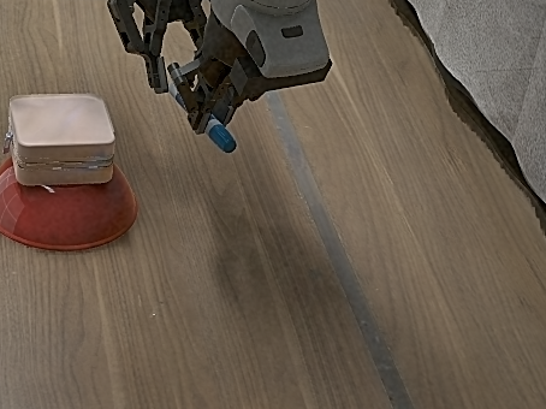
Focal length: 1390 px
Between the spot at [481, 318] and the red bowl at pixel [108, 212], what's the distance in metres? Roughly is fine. roughly 0.4 m
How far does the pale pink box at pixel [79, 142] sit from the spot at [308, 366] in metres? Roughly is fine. roughly 0.3 m
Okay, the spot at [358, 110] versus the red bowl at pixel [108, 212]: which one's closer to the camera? the red bowl at pixel [108, 212]
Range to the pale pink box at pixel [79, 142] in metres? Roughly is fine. roughly 1.4 m
